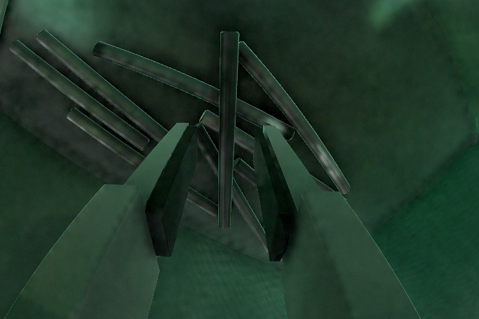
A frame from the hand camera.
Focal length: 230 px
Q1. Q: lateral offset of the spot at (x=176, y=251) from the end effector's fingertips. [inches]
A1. 1.0 inches to the left

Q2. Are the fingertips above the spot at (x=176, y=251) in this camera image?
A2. yes

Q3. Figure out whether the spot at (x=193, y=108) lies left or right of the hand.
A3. left

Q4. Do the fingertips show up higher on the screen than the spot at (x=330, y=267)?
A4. yes

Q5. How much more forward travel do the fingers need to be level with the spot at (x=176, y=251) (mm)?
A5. 7 millimeters

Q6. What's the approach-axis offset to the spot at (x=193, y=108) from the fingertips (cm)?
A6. 2.0 centimeters

